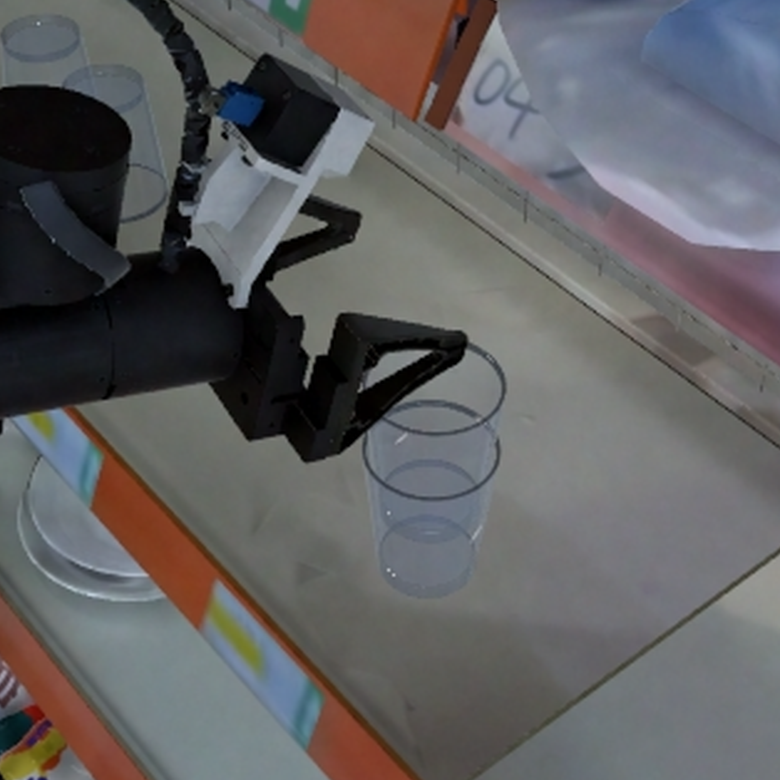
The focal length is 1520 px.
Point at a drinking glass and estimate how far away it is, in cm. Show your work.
Pixel: (453, 527)
Opposite edges: (370, 514), (486, 518)
Size in pixels = sqrt((486 - 370)^2 + (518 - 514)^2) = 116 px
Physical size ≈ 5.7 cm
Depth = focal length * physical size / size in pixels = 1520 * 5.7 / 116 = 74.7 cm
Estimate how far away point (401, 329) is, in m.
0.624
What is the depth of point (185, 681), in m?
1.191
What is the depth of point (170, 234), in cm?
59.9
